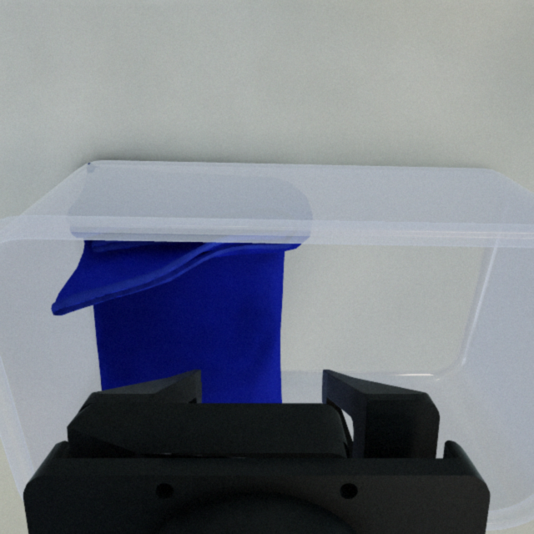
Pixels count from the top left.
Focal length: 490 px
In the wrist cam, what up/down offset separates the end effector's pointing axis from the spot at x=113, y=28?
Answer:
up by 5.8 inches
How far is the spot at x=146, y=52 in front of your fingers, counting only the gripper's forward direction?
Answer:
1.6 inches
How far must the arm move sideways so the gripper is aligned with the spot at x=3, y=516?
Answer:
left by 7.6 inches
What left-right and up-down translation of the end effector aligns it with the spot at x=146, y=52, leaving depth alone?
Answer:
left by 2.0 inches and up by 5.5 inches
